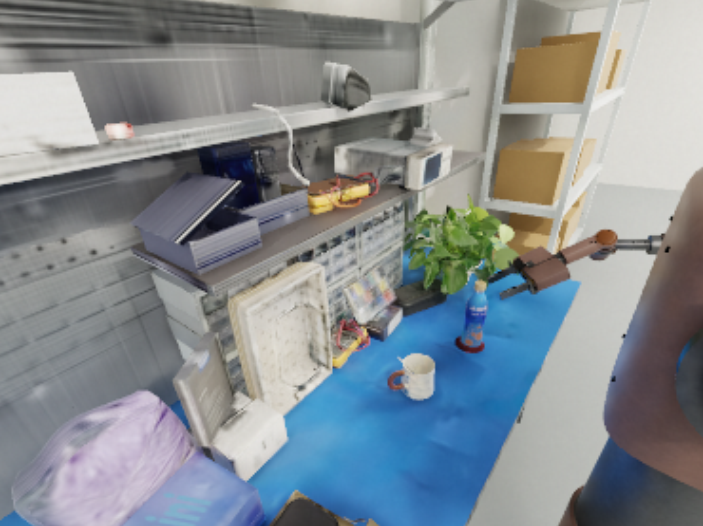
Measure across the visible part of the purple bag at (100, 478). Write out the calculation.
True size: about 19.9 cm
Edge pixels: (52, 435), (136, 510)
Apparent size = sqrt((136 - 52)^2 + (510 - 435)^2) = 113 px
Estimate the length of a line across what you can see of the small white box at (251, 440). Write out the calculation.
True size: about 12.5 cm
Edge pixels: (230, 419), (269, 459)
Apparent size = sqrt((269 - 230)^2 + (459 - 419)^2) = 56 px
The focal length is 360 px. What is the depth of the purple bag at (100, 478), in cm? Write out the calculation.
Distance = focal length * true size / apparent size = 360 * 19.9 / 113 = 63.4 cm
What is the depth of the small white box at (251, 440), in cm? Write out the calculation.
Distance = focal length * true size / apparent size = 360 * 12.5 / 56 = 80.4 cm
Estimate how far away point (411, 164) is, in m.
0.958
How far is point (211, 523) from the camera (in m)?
0.612
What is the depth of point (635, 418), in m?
0.404
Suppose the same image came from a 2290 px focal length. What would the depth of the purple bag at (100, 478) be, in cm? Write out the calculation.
Distance = focal length * true size / apparent size = 2290 * 19.9 / 113 = 403.3 cm
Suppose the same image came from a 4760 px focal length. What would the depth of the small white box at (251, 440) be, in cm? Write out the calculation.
Distance = focal length * true size / apparent size = 4760 * 12.5 / 56 = 1062.5 cm
